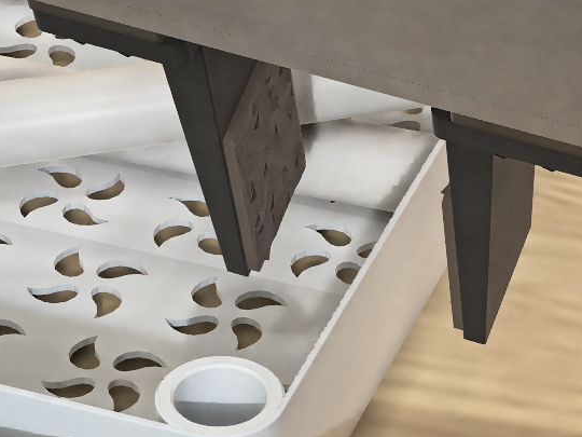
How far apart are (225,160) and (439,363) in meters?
0.082

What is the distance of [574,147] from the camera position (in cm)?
50.6

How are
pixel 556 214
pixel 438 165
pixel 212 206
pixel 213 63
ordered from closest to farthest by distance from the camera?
pixel 213 63 → pixel 212 206 → pixel 438 165 → pixel 556 214

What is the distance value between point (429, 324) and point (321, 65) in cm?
13.8

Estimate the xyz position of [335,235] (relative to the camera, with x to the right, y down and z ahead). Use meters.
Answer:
(0.009, 0.003, 0.660)

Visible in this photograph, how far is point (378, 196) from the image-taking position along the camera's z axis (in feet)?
2.133

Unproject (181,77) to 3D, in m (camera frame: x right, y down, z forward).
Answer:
(-0.018, -0.023, 0.544)

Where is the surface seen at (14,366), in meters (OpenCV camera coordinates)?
(-0.052, 0.028, 0.618)

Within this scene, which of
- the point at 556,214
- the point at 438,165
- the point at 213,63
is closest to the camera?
the point at 213,63

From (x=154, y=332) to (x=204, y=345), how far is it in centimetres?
1.0

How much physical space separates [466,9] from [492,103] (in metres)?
0.024

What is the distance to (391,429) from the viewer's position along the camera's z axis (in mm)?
609

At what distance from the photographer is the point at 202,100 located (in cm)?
54.8

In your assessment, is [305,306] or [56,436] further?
[305,306]

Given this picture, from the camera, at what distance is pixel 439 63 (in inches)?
19.41

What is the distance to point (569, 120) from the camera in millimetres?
493

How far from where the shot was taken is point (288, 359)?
24.36 inches

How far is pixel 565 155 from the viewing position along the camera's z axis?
509 millimetres

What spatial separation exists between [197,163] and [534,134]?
3.19 inches

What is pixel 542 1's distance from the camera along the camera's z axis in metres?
0.468

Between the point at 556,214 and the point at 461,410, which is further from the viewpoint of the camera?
the point at 556,214

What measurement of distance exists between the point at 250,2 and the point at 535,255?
170 mm

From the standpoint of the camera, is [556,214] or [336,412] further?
[556,214]
